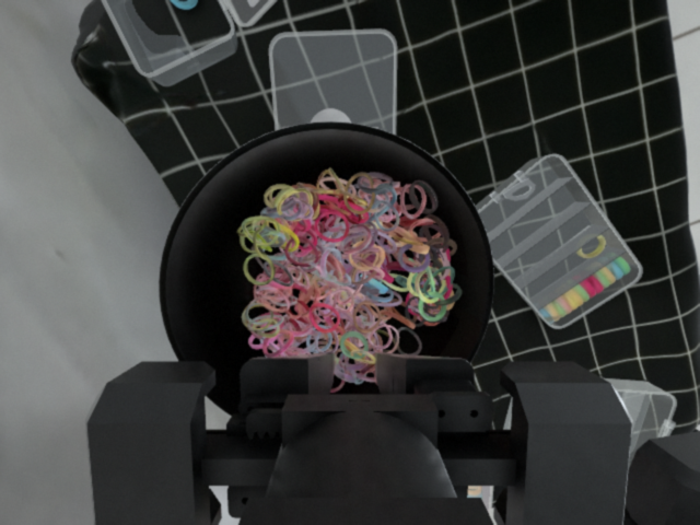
Depth comparison of the small clear hinged box at (158,63) and the clear compartment box at (547,228): the farther is the clear compartment box.
The real-world distance between the small clear hinged box at (158,63) and the clear compartment box at (547,228) is approximately 286 mm.
Looking at the point at (479,266) and the point at (639,346), what sits nearer the lens is the point at (479,266).
The camera is separated from the point at (74,57) by 197 mm.
The camera sees the point at (194,114) at a depth of 207 mm.
The range from the camera to the point at (417,462) is 79 mm.
From where the picture was taken, the point at (183,455) is about 101 mm away.
The z-distance from the camera to the point at (395,36) is 202 mm.
